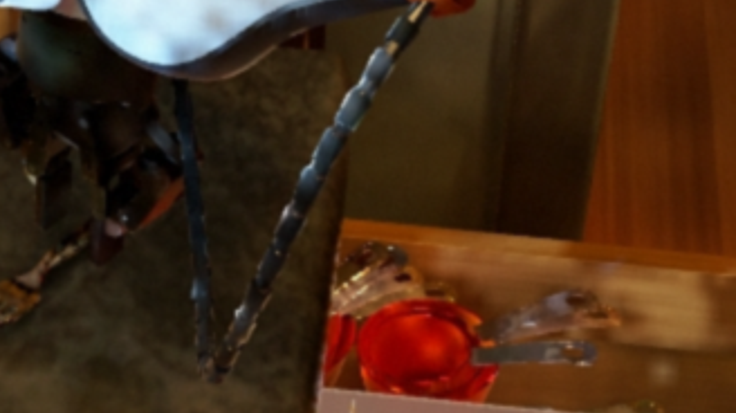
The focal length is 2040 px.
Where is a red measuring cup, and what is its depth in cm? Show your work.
Position in the image: (409, 358)
Edge pixels: (368, 353), (596, 353)
Apparent span = 596 − 368 = 228 px
Actual span ≈ 13.4 cm
Distance from the camera = focal length × actual span / apparent span = 2040 × 13.4 / 228 = 119.9 cm
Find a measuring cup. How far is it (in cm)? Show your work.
Position in the image: (557, 304)
Edge pixels: (475, 332), (594, 295)
Apparent span = √((594 − 475)² + (332 − 295)²) = 125 px
Actual span ≈ 7.9 cm
Distance from the camera = focal length × actual span / apparent span = 2040 × 7.9 / 125 = 128.9 cm
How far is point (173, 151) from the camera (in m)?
1.018
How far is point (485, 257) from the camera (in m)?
1.258
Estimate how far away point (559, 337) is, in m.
1.288
